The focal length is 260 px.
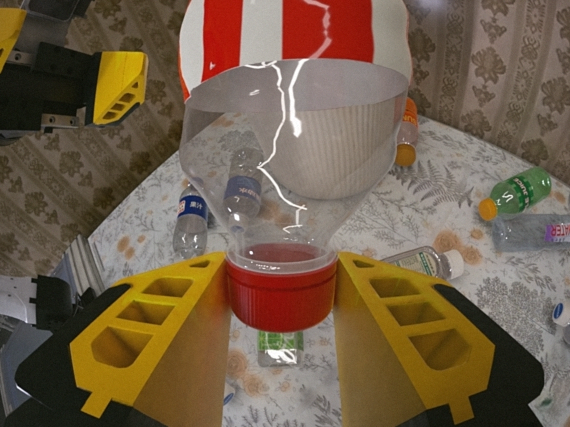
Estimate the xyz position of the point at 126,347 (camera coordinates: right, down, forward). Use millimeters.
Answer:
(-34, 29, 44)

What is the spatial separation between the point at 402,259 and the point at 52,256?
0.81 metres

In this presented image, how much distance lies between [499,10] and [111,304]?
54.2 cm

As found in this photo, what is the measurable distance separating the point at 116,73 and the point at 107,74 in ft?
0.05

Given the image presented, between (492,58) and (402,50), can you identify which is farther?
(492,58)

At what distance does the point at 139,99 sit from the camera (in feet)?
0.50

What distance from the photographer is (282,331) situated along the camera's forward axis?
6.8cm

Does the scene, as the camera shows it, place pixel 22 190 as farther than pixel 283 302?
Yes

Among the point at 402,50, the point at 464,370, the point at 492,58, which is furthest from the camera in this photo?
the point at 492,58

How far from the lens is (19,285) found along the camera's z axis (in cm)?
23.5

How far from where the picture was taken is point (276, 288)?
0.07 metres

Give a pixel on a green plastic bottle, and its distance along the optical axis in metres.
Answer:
[525,197], 0.268 metres

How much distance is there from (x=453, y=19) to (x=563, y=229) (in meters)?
0.38

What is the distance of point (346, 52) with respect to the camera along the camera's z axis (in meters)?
0.05

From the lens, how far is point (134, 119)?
1.852 feet

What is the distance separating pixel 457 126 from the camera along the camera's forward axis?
0.46m

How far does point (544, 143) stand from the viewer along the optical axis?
1.026 feet

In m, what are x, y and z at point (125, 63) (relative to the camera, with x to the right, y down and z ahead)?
(-0.105, -0.099, 0.130)
